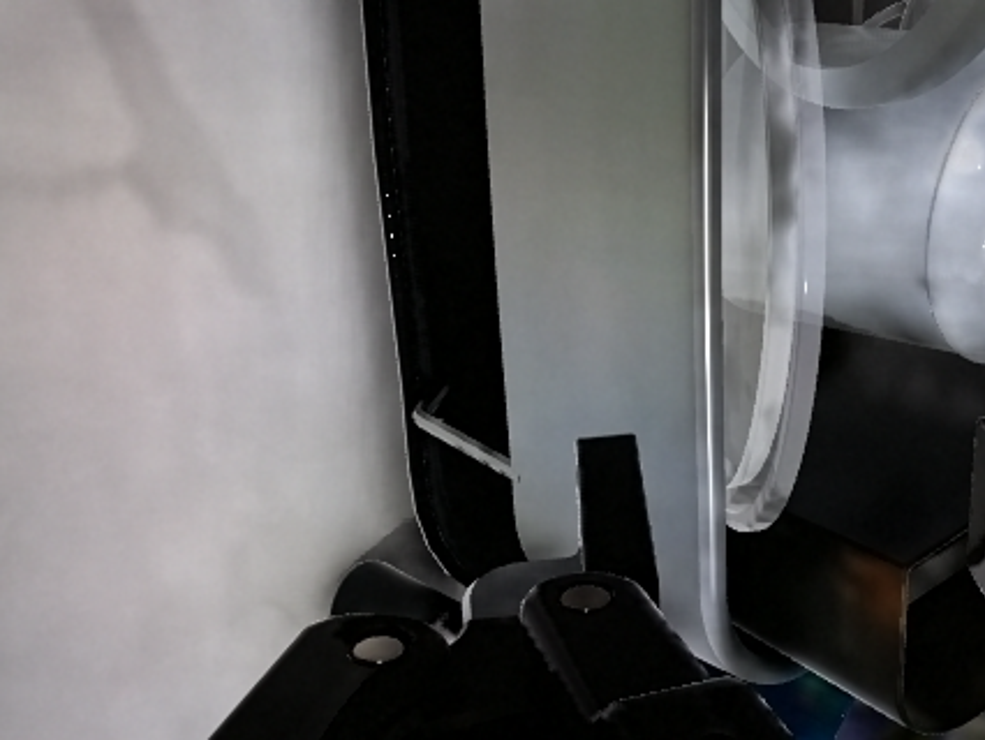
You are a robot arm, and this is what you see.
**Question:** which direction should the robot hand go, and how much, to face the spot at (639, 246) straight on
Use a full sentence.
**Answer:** In the plane at right angles to the fingers, the tool must move to align with the spot at (639, 246) by 11mm left and 2mm up.

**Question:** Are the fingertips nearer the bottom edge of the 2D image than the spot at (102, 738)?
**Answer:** No.

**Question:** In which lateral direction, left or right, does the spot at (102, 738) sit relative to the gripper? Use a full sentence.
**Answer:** Horizontally, the spot at (102, 738) is offset from the gripper to the left.

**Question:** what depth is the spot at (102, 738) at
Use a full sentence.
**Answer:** The range from the camera to the spot at (102, 738) is 340mm.

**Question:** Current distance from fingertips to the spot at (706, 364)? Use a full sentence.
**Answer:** The distance from the fingertips to the spot at (706, 364) is 102mm.

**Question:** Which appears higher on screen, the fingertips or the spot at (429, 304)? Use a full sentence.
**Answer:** In the photo, the spot at (429, 304) appears higher than the fingertips.

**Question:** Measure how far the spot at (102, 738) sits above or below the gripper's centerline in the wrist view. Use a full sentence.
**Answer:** To line the gripper up with the spot at (102, 738) in its own frame, it must move 130mm down.

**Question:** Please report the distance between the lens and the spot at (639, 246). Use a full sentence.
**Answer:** The spot at (639, 246) is at a depth of 275mm.

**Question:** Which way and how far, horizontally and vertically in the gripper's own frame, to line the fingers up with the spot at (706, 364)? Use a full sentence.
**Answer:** The alignment correction needed for the spot at (706, 364) in the gripper's own frame is 2mm right and 19mm down.

